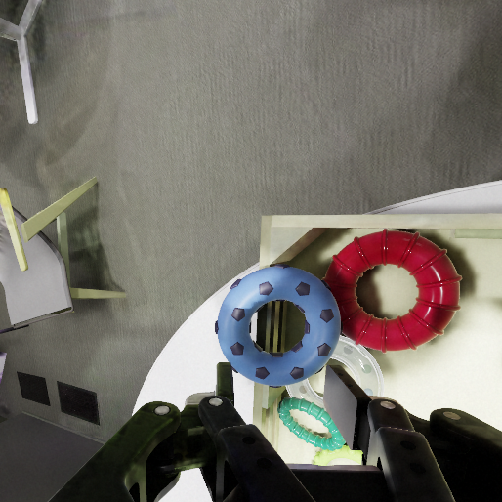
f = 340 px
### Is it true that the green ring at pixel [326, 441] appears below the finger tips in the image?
yes

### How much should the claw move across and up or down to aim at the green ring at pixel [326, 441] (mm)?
right by 69 mm, down by 114 mm

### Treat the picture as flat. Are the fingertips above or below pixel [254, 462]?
above

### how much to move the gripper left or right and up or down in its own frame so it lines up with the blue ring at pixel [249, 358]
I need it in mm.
left by 5 mm, down by 24 mm

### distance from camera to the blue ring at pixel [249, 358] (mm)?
256 mm

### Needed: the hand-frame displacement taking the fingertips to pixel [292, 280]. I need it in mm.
right by 25 mm, up by 36 mm, forward by 87 mm

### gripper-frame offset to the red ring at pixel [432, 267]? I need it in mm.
right by 117 mm, up by 48 mm, forward by 77 mm

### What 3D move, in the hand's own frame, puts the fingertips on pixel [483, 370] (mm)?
right by 166 mm, down by 28 mm, forward by 78 mm

